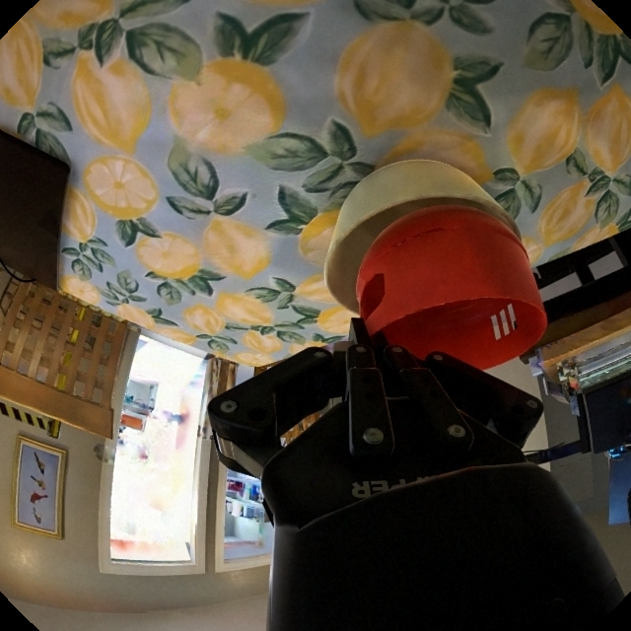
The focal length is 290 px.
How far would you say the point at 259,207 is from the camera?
0.734 feet

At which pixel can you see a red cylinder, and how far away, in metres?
(421, 267), 0.129 metres

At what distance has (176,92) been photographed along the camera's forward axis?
0.130 meters

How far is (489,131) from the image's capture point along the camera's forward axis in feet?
0.480

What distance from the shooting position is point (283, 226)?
243 mm

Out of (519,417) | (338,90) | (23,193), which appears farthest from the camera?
(23,193)

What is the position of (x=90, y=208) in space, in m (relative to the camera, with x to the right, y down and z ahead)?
(-0.217, -0.103, 0.205)

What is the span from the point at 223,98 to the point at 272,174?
0.069 meters

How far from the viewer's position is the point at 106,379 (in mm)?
615

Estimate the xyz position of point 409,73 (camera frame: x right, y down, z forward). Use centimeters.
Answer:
(5.6, -14.3, 12.2)

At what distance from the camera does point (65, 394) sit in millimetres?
542

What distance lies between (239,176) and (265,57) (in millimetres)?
94

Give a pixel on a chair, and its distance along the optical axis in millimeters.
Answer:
(22, 383), 456 millimeters

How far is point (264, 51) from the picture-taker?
0.373ft

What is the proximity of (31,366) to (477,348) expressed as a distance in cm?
91.8

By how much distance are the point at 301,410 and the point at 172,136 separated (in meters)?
0.196

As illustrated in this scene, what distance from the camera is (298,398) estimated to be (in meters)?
0.124

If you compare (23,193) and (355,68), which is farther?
(23,193)

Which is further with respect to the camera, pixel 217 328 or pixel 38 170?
pixel 217 328
